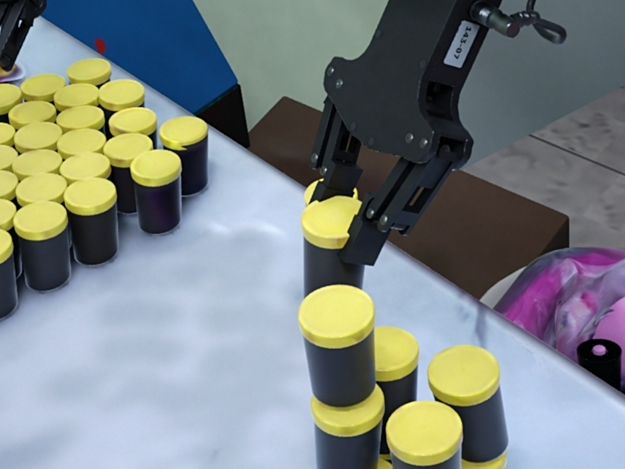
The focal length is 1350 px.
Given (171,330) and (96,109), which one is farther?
(96,109)

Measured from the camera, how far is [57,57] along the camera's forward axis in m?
1.104

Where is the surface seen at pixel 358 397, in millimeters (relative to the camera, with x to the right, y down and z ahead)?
(20, 70, 579)

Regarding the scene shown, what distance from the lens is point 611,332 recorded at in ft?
3.104

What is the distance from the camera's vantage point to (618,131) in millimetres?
2275

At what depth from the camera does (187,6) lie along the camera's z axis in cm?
161.6

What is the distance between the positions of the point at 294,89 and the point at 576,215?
1.635ft

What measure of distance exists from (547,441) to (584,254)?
26.7 centimetres

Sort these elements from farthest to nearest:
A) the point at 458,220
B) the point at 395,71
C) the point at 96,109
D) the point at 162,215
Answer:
the point at 458,220 > the point at 96,109 > the point at 162,215 > the point at 395,71

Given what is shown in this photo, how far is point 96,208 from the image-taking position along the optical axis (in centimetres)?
83.0

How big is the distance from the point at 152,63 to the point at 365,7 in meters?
0.484

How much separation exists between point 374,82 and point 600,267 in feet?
1.236

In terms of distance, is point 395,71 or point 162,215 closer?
point 395,71

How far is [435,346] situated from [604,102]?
1.677m

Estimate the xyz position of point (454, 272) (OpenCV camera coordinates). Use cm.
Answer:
(15.6, 4.1, 148.4)

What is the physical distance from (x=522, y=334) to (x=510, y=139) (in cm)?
154.1

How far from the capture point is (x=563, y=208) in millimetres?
2114

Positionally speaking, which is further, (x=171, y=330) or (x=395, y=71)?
(x=171, y=330)

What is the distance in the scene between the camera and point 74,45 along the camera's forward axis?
3.667 feet

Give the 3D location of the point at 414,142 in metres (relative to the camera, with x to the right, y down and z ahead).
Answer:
(0.044, -0.040, 0.576)

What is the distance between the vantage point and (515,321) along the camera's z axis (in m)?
0.865

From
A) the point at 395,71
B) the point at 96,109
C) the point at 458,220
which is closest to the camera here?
the point at 395,71

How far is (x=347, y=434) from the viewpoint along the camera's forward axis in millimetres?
580
